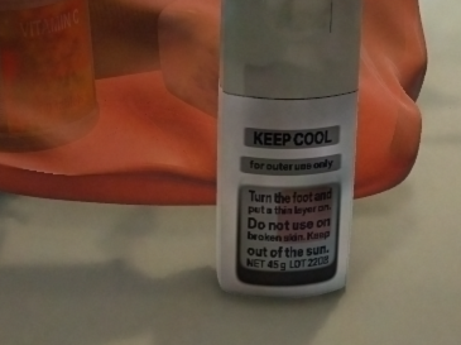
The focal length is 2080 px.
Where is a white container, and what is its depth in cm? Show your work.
Pixel: (259, 229)
Edges: (217, 187), (353, 193)
Apparent size = √((353 - 217)² + (193 - 187)²) = 136 px
Real size ≈ 4.6 cm
Distance from the camera = focal length × real size / apparent size = 2080 × 4.6 / 136 = 70.4 cm
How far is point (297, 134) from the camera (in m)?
0.69
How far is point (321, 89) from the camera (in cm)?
68.1
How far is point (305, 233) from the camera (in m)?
0.70
